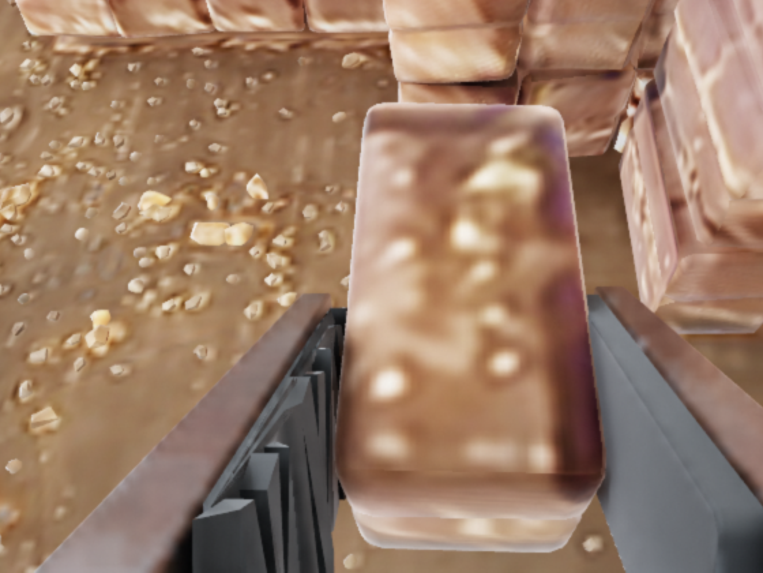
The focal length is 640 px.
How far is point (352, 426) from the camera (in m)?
0.067
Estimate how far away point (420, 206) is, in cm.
8.2
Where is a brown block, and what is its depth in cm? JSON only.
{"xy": [436, 332], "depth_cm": 7.2}
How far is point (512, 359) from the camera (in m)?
0.071
